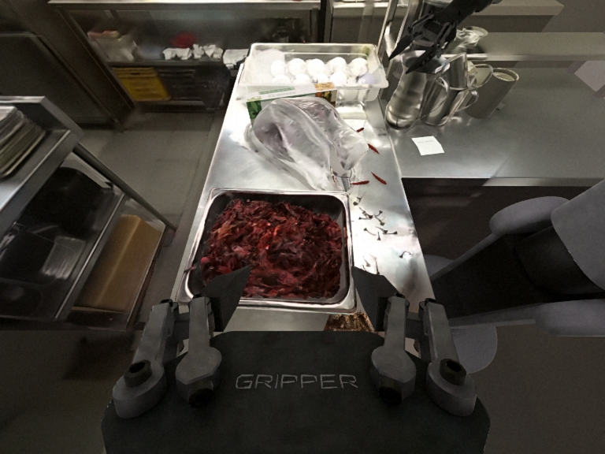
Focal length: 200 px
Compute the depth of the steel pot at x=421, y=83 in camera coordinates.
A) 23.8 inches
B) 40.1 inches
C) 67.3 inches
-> A
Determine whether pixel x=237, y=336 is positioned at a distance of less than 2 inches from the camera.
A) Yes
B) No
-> B
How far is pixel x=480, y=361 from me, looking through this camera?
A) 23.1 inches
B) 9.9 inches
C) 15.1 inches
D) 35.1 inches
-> D
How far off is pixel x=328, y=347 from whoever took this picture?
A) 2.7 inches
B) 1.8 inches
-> A
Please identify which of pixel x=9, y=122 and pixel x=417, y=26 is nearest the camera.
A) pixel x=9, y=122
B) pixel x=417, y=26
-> B
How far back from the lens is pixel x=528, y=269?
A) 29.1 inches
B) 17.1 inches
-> B
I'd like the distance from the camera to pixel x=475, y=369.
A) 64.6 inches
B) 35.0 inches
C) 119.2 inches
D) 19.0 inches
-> B
